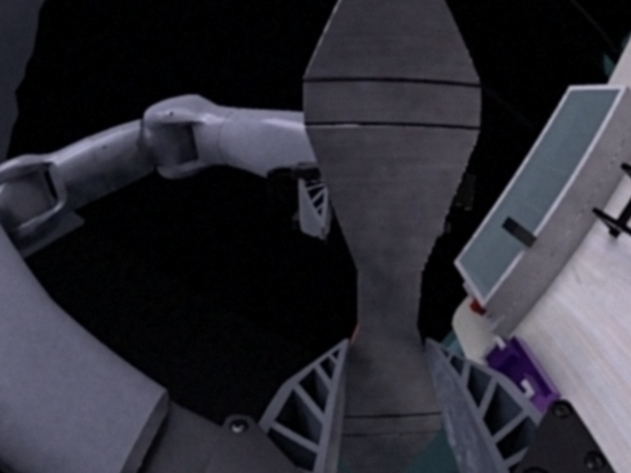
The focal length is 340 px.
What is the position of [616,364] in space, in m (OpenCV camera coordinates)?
(0.239, 0.107, 0.186)

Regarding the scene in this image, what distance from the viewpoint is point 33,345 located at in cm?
21.2

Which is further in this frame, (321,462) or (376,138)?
(376,138)

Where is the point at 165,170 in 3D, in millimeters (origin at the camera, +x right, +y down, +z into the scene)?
(-232, -100, 488)

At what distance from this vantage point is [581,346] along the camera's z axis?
0.232 meters

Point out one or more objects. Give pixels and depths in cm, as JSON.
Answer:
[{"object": "flat strip", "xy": [375, 62], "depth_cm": 9.4}]

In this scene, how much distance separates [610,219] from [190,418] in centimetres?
41.0

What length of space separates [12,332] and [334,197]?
0.978ft

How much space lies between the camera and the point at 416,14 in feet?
0.286

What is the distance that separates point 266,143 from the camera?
0.382 m

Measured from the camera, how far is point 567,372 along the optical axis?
23.3 cm

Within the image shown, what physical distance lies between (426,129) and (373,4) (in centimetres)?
4.4

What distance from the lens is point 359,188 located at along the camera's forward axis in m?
0.107

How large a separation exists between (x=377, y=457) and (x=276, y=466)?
0.117 m

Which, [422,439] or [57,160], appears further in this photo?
[57,160]

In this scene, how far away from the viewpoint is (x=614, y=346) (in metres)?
0.197

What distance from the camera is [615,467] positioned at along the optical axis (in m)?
0.136

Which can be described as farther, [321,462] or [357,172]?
[357,172]
